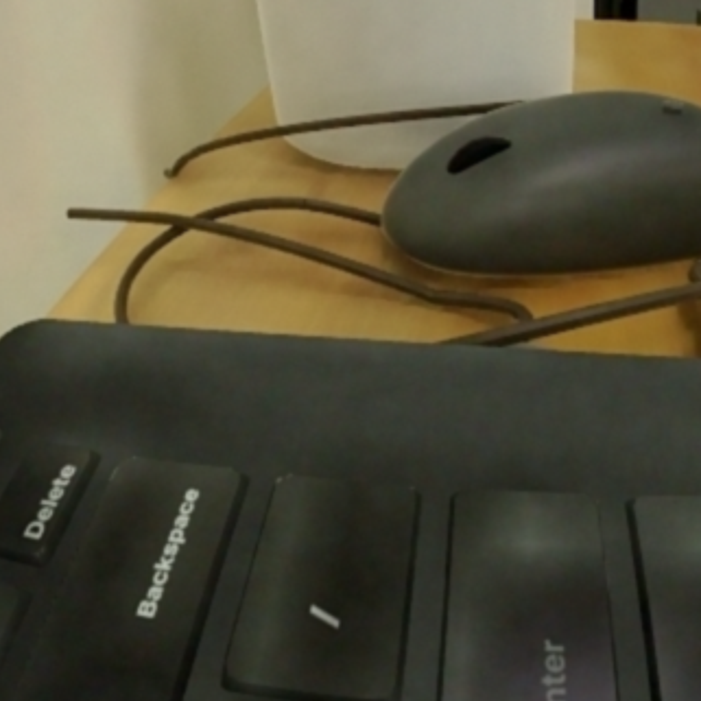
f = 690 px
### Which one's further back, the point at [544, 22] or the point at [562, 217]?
the point at [544, 22]

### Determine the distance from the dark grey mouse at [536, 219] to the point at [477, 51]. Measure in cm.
approximately 6.5 centimeters

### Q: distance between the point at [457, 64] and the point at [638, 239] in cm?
approximately 7.2 centimeters

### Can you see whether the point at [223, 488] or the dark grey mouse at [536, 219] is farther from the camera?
the dark grey mouse at [536, 219]

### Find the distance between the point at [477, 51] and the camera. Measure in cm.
approximately 17.1 centimeters

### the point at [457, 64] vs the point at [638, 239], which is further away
the point at [457, 64]

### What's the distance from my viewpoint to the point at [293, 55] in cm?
approximately 18.8 centimeters

